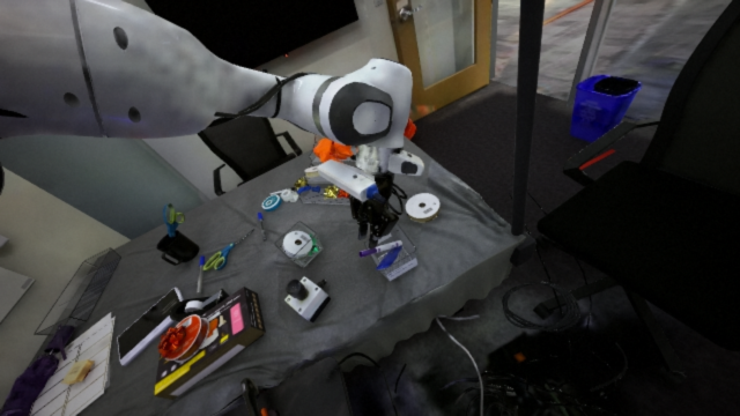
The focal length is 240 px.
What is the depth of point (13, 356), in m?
0.776
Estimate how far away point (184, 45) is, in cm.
20.4
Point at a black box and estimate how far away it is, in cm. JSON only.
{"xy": [235, 322], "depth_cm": 58.7}
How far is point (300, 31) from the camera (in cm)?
176.1
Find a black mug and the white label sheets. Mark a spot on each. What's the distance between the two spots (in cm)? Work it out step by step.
Black mug: at (182, 247), depth ≈ 85.9 cm
White label sheets: at (52, 395), depth ≈ 67.6 cm
Difference in the image plane ≈ 44.6 cm
Depth difference = 85.9 − 67.6 = 18.3 cm
Straight-line distance = √(difference in the image plane² + depth difference²) = √(44.6² + 18.3²) = 48.2 cm
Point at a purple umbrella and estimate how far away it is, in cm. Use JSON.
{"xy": [30, 385], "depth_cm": 68.1}
